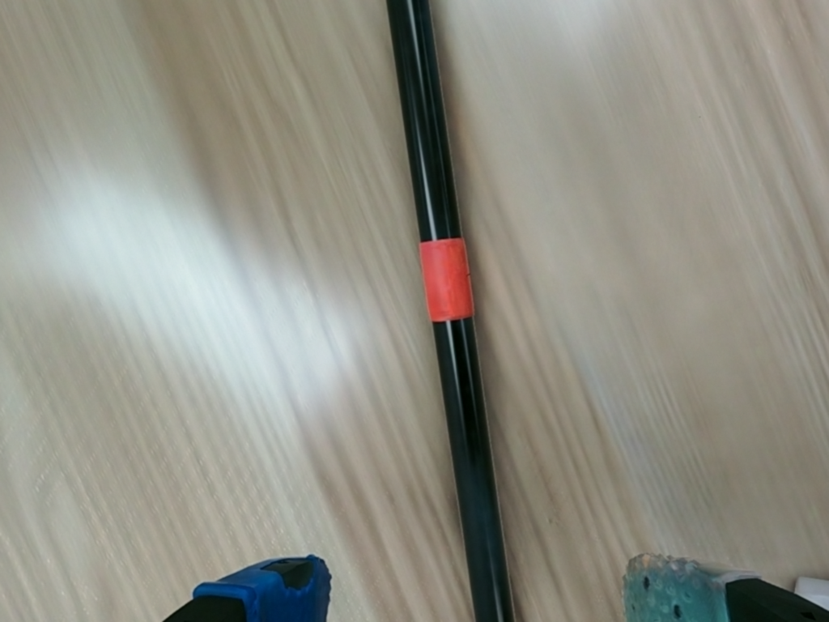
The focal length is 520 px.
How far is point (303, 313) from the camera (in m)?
0.152
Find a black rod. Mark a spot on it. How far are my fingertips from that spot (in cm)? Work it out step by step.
Where the fingertips would meet: at (471, 574), depth ≈ 11.8 cm
Black rod: at (460, 347), depth ≈ 13.6 cm
Forward = object depth − fingertip depth = 13.6 − 11.8 = 1.8 cm
Right of the fingertips ≈ -0.1 cm
Down from the fingertips ≈ -5.0 cm
Total distance = √(forward² + right² + down²) = √(1.8² + (-0.1)² + (-5.0)²) = 5.3 cm
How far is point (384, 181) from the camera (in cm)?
14.7
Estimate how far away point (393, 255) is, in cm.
14.8
